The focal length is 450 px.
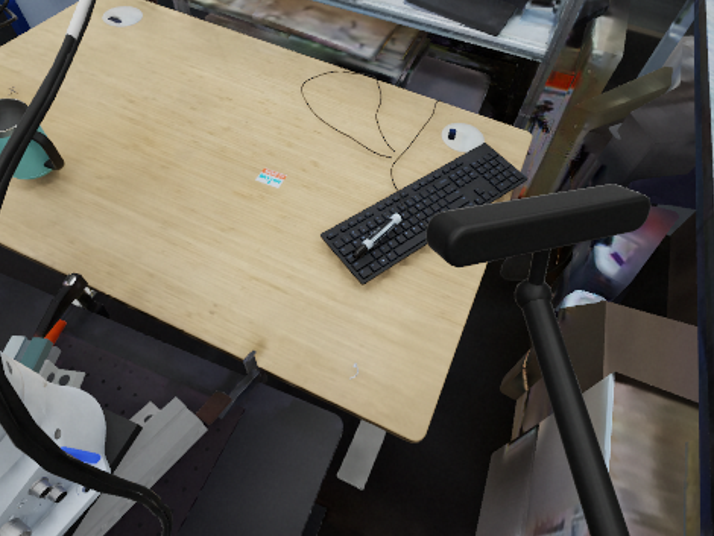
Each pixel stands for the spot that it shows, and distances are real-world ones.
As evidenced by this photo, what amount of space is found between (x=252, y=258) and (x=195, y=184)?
0.216 metres

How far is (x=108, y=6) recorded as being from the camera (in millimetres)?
1212

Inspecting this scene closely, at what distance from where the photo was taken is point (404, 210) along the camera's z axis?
866 millimetres

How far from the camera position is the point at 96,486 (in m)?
0.244

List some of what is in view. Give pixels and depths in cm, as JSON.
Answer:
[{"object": "black keyboard", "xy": [474, 189], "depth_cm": 91.2}]

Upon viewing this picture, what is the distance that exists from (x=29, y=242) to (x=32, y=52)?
583 mm

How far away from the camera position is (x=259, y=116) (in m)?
1.017

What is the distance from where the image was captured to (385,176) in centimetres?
94.1

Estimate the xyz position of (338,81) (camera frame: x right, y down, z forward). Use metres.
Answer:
(-0.045, -0.458, 1.106)

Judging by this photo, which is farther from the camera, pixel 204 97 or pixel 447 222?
pixel 204 97

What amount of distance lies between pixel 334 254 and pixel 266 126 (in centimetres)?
37.0

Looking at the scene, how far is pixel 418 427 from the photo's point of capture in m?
0.669

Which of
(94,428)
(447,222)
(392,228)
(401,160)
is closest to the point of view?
(447,222)

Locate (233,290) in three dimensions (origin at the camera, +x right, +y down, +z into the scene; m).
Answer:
(-0.208, 0.037, 0.772)

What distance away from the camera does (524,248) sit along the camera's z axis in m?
0.309

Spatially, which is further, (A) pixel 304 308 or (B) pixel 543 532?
(B) pixel 543 532

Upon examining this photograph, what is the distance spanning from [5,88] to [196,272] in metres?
0.676

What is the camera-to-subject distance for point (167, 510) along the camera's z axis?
0.341 metres
